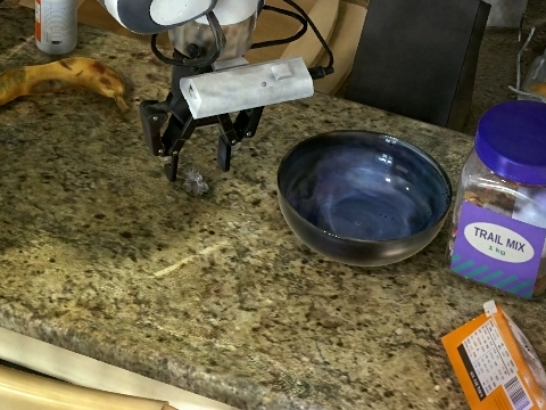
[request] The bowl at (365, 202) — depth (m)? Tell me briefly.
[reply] Looks like 1.97 m.
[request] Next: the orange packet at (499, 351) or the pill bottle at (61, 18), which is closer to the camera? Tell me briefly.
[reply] The orange packet is nearer.
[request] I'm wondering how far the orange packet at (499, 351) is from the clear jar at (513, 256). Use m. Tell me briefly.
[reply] About 0.12 m, straight-line.
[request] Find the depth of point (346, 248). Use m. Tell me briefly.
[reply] Roughly 1.84 m.
